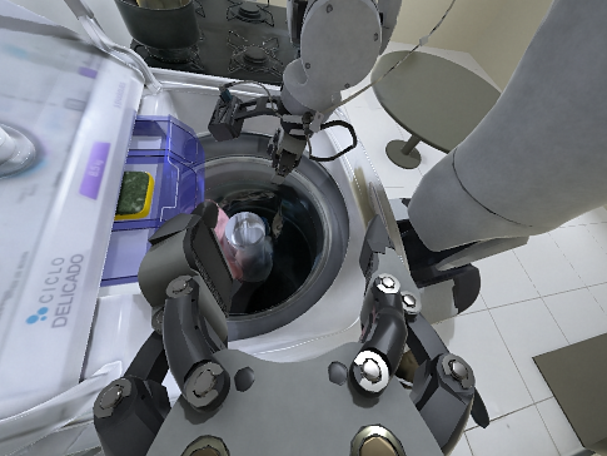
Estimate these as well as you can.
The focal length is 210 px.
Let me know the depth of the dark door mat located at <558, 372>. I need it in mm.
1181
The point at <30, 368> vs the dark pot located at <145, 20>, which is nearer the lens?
point at <30, 368>
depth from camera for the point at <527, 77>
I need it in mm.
269
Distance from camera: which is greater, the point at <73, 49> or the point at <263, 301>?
point at <263, 301>
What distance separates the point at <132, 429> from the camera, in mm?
57
